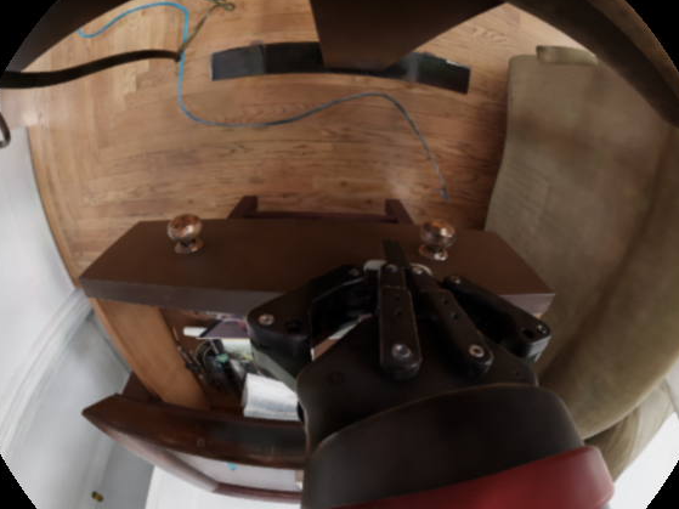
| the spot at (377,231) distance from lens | 22.1 cm. |
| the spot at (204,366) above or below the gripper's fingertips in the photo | Below. |
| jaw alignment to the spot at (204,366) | 21.2 cm left; 19.1 cm down. |
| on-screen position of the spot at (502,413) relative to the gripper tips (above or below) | Below. |
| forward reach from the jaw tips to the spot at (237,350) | 3.9 cm. |
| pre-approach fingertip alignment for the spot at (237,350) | 14.6 cm left; 14.0 cm down. |
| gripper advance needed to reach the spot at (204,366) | 4.9 cm. |
